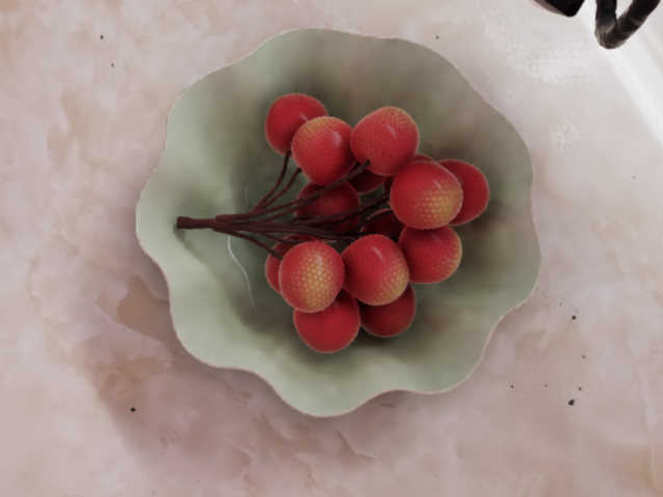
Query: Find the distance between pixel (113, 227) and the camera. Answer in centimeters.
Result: 110.0
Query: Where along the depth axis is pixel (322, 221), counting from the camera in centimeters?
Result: 105.6
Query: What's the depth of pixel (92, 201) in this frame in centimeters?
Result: 110.4
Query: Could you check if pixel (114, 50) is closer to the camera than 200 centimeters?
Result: yes
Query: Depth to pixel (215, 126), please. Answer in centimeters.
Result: 108.7
